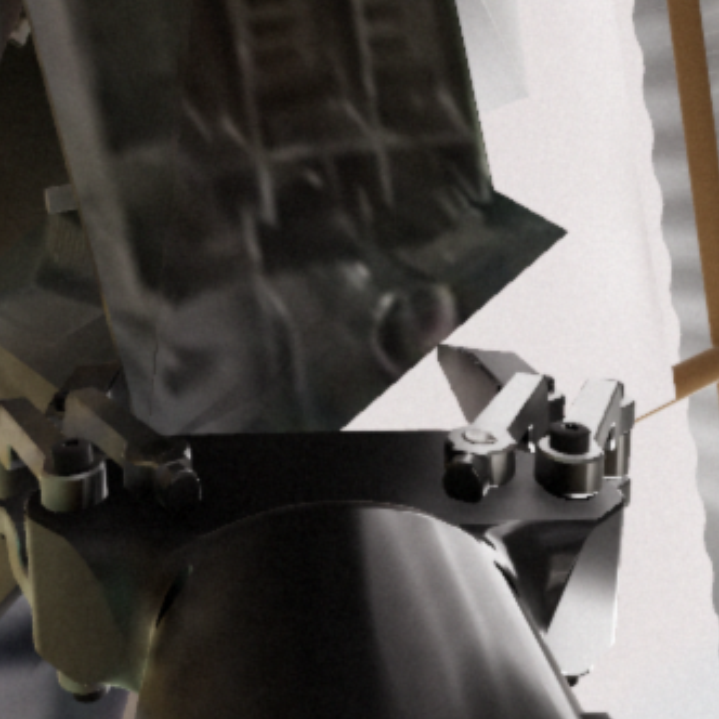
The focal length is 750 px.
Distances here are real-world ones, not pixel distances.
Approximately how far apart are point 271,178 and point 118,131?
47mm

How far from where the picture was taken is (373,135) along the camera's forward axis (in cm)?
21.7

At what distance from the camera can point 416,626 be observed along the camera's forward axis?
0.072 meters

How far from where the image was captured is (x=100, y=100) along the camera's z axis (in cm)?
15.7

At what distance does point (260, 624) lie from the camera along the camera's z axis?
74 millimetres

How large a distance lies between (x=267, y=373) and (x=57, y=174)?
454mm

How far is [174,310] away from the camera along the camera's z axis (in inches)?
7.15

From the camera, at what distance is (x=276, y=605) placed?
0.248 feet

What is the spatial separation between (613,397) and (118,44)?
127 mm

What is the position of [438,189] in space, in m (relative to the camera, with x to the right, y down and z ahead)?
(0.024, -0.055, 0.239)

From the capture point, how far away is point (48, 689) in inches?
7.24

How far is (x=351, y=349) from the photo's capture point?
0.699 ft

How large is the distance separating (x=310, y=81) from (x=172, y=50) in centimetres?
4.7

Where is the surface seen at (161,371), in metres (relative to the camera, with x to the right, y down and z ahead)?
(-0.049, 0.003, 0.181)

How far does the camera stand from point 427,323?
0.750 feet

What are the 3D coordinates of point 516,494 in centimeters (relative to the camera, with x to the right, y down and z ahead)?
(2.3, 2.0, 12.4)
